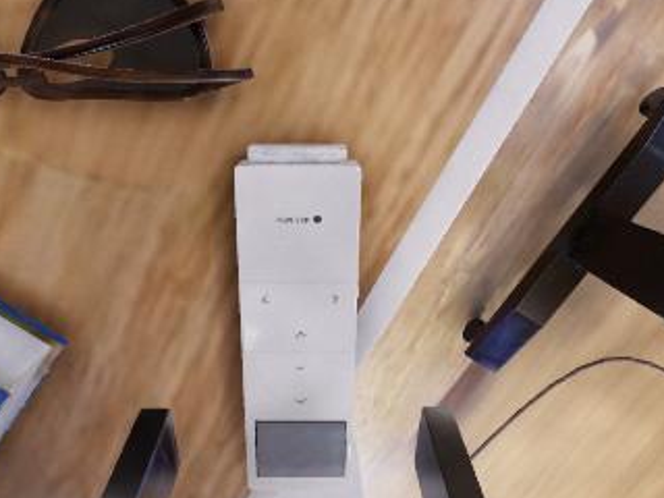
Measured point to point, pixel 584,413 and the white remote control at 312,382 are 116.9 centimetres apart.
Measured point to point, pixel 318,420 and pixel 69,71 are 14.2 centimetres apart.
Measured point to point, pixel 625,467 and pixel 638,432 are 10.4 centimetres apart.
Measured point to point, pixel 63,220 and pixel 293,227 are 8.5 centimetres apart.
The z-distance from the camera to the white remote control at 312,382 is 16.8 centimetres.
Of the two, pixel 584,413 and pixel 293,227, the farther is pixel 584,413.
The distance from the camera to pixel 63,220 is 15.7 centimetres.
From the lens, pixel 318,420 is about 17.3 centimetres away.
